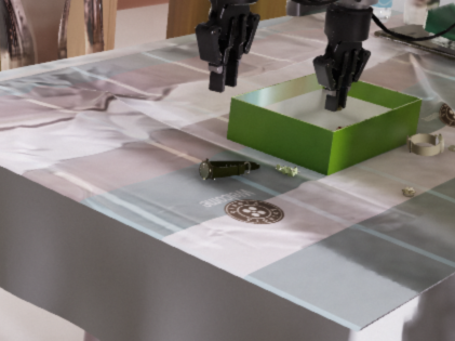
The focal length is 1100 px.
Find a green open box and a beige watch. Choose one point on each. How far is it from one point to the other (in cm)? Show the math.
Green open box: pixel (380, 117), depth ≈ 180.2 cm
Beige watch: pixel (418, 149), depth ≈ 184.7 cm
Gap across the image ≈ 8.8 cm
Depth gap = 184.7 − 180.2 = 4.5 cm
Straight-line distance = √(gap across the image² + depth gap²) = √(8.8² + 4.5²) = 9.9 cm
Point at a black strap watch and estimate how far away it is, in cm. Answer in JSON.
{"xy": [216, 170], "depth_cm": 164.6}
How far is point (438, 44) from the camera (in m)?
2.493
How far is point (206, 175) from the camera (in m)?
1.648
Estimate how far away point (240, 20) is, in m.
1.510
